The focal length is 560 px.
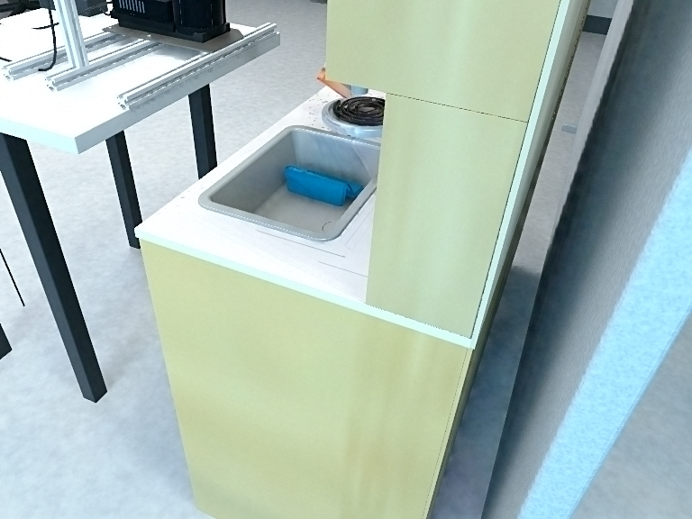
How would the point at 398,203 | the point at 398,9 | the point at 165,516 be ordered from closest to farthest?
the point at 398,9 → the point at 398,203 → the point at 165,516

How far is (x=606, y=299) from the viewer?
39.2 cm

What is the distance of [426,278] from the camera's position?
1.635 feet

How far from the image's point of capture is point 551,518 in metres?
0.487

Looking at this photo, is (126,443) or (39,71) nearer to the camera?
(39,71)

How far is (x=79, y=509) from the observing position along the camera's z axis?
98.4 centimetres

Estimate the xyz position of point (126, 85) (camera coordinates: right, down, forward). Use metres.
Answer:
(-0.333, -0.264, 0.849)

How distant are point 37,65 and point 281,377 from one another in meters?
0.636

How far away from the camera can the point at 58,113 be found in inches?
29.81

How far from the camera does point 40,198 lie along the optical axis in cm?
88.5

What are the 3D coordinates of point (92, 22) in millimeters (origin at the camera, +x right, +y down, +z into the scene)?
(-495, -463, 1092)

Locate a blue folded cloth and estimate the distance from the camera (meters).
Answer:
[311,181], 0.803 meters

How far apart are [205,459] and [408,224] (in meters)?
0.590

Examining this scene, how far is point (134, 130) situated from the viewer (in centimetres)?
216.7

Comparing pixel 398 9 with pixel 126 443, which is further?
pixel 126 443

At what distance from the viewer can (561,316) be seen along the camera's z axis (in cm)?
65.6

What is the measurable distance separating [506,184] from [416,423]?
12.27 inches

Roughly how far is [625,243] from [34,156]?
206.7 cm
